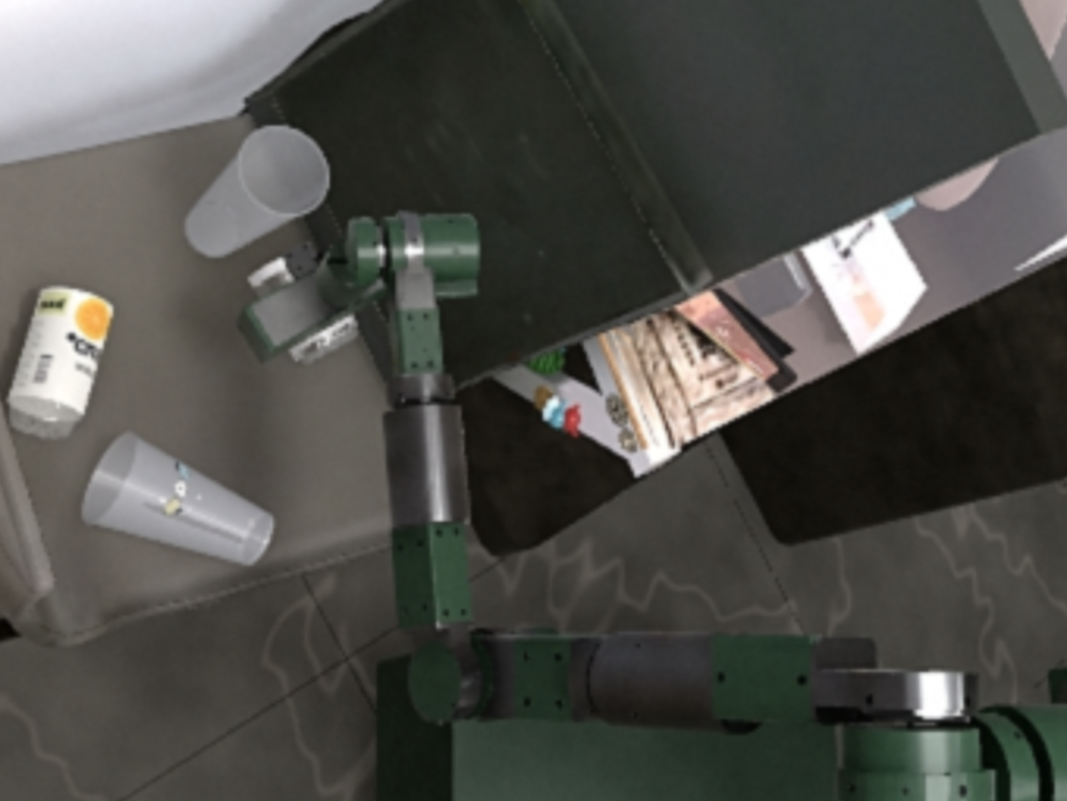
the plain frosted plastic cup at (252, 186) width (real): 0.07 metres
the frosted plastic cup at (152, 491) real width: 0.07 metres
distance from camera to the plain frosted plastic cup at (252, 186): 1.58 metres
the frosted plastic cup at (152, 491) estimated length: 0.16 metres
estimated depth of the frosted plastic cup at (152, 491): 1.43 metres
